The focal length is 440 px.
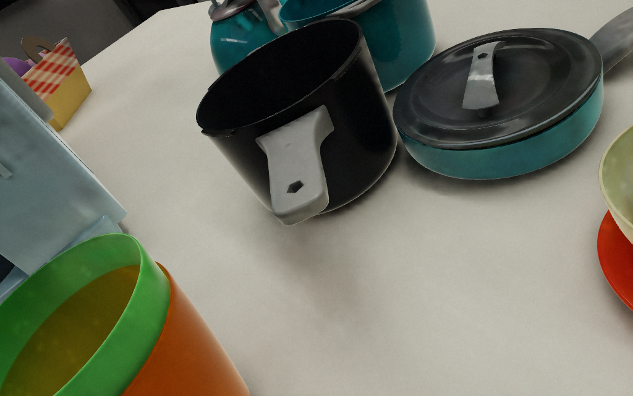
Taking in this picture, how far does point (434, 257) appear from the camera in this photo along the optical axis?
222 mm

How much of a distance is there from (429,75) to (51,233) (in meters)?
0.279

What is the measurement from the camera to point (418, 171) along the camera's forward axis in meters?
0.274

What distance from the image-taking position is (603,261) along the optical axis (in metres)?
0.168

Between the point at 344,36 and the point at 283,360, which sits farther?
the point at 344,36

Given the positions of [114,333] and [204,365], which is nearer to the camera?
[114,333]

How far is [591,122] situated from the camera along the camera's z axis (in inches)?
8.72

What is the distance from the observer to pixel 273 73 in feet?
1.075

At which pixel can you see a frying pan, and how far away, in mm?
[535, 158], 221 mm

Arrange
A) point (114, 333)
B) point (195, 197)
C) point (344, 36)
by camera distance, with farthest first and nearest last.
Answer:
1. point (195, 197)
2. point (344, 36)
3. point (114, 333)

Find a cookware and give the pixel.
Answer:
(496, 73)

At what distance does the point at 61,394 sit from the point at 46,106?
0.433 meters

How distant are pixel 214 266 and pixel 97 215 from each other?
0.338 ft

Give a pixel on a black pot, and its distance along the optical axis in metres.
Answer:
(277, 135), 0.224 metres

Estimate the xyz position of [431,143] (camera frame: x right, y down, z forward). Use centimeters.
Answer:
(6.2, -2.9, 23.8)

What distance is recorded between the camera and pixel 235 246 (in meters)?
0.302

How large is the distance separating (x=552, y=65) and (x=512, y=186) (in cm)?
7.2

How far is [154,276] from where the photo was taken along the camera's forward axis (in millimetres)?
154

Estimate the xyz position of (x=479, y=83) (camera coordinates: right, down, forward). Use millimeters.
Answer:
(86, -61, 236)

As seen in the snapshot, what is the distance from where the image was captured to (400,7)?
315 mm
